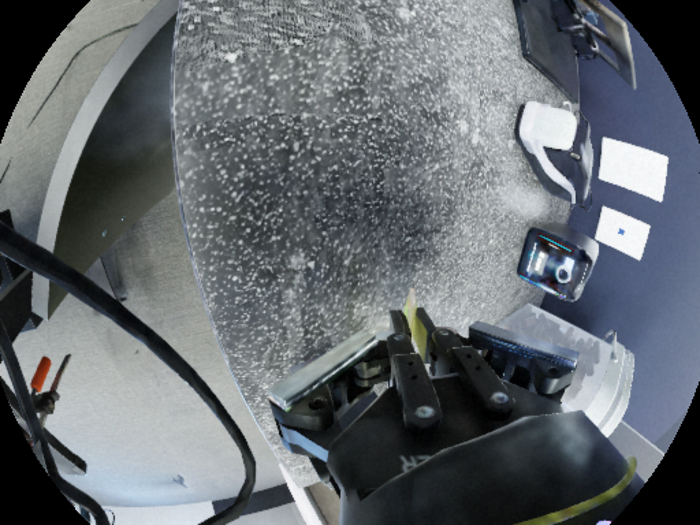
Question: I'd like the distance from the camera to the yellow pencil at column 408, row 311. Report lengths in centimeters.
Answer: 15.2 centimeters.

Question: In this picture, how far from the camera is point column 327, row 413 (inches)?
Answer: 2.8 inches.

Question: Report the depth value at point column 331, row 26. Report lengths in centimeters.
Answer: 9.7 centimeters.

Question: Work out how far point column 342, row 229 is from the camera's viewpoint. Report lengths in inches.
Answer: 6.0 inches.

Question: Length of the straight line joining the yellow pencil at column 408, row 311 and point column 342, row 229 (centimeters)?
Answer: 6.4 centimeters.

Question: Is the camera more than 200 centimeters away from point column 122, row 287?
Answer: Nope.

